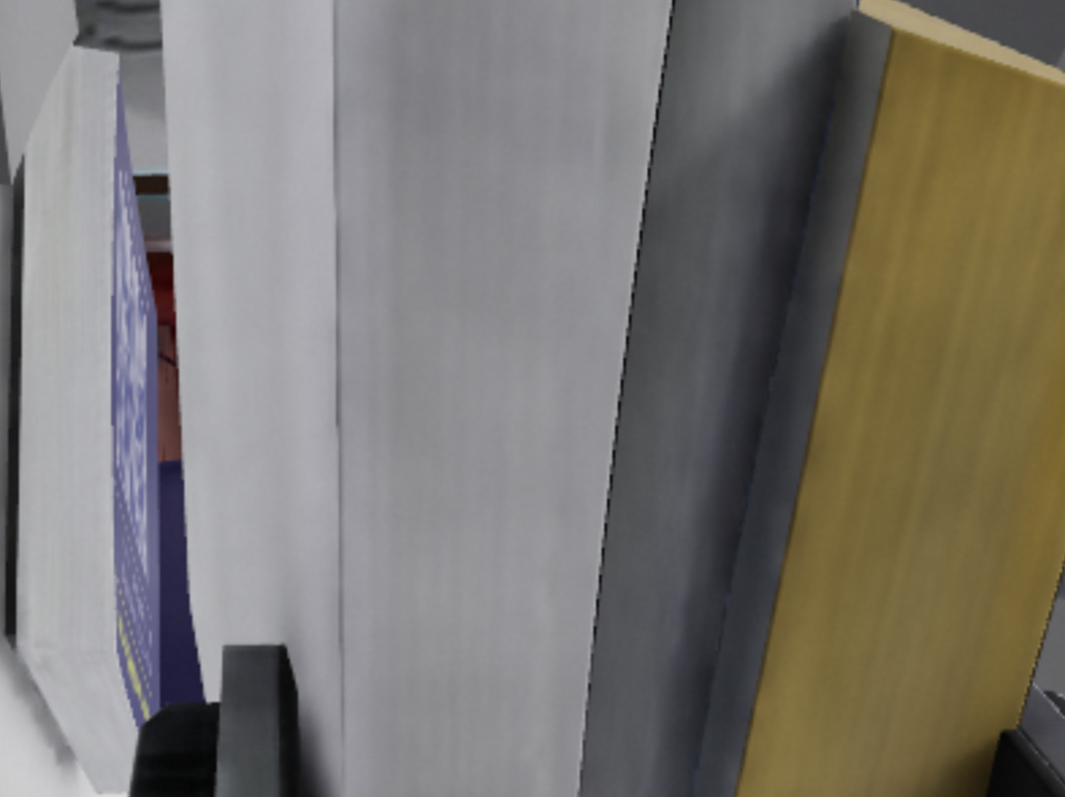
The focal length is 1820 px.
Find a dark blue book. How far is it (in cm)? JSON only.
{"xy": [101, 267], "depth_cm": 63.2}
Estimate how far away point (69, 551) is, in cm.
59.7
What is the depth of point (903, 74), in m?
0.118
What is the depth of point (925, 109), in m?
0.120
